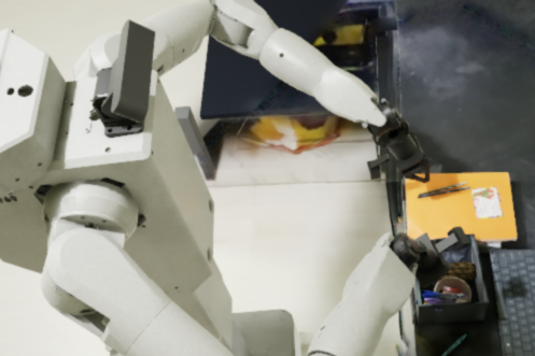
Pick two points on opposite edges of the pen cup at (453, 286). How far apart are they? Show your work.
True span ≈ 7.8 cm
Edges: (438, 282), (471, 292)
Span in the image = √((471 − 438)² + (292 − 282)²) = 34 px
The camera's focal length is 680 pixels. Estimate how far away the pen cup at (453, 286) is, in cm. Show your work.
Depth = focal length × true span / span in the image = 680 × 7.8 / 34 = 156.0 cm
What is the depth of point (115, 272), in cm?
105.4
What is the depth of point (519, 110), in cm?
191.1
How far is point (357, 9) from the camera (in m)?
2.76
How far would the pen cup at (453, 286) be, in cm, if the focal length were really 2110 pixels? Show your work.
Depth = focal length × true span / span in the image = 2110 × 7.8 / 34 = 484.1 cm
